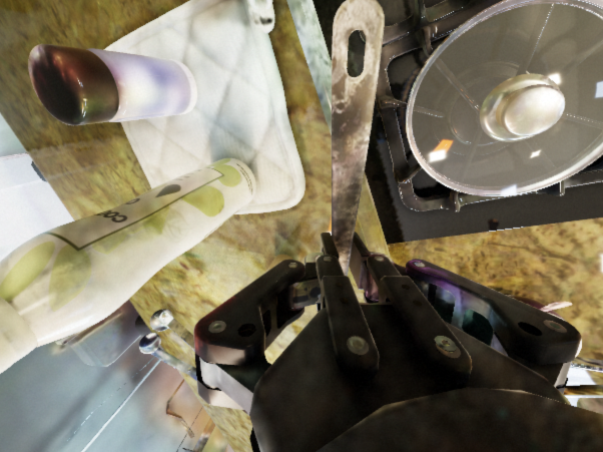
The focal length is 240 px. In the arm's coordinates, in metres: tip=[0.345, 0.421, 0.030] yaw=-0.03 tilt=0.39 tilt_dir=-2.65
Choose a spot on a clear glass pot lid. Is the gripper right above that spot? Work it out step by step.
Clear glass pot lid: pixel (522, 94)
Going straight down, the gripper lands at: (349, 206)
Gap right in the picture ~ 0.127 m
Gap up in the picture ~ 0.101 m
Picture right, in the arm's axes = (cos(yaw), sin(yaw)) = (cos(-0.03), sin(-0.03)) = (1.000, -0.030)
Picture up, in the arm's axes = (-sin(yaw), cos(yaw)) = (0.030, 1.000)
Move = gap right * picture right + gap up * picture up = 0.127 * (1.000, -0.030) + 0.101 * (0.030, 1.000) = (0.130, 0.097) m
New position = tip + move = (0.345, 0.421) + (0.130, 0.097) = (0.475, 0.518) m
Distance to move = sqrt(0.130**2 + 0.097**2) = 0.162 m
Lined up (within 0.02 m)? 0.162 >= 0.02, so no
